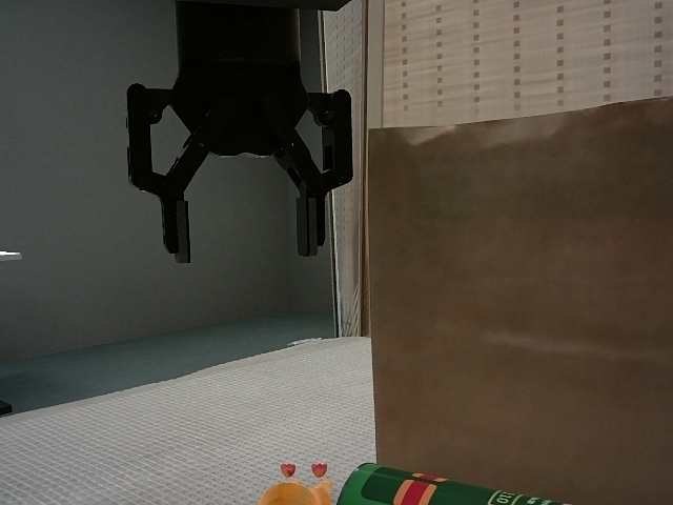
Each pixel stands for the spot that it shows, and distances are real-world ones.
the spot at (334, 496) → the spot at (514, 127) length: 12 in
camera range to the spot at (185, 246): 16 in
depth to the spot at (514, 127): 17 in
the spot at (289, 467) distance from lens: 21 in
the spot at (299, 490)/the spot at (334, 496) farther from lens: The spot at (334, 496)
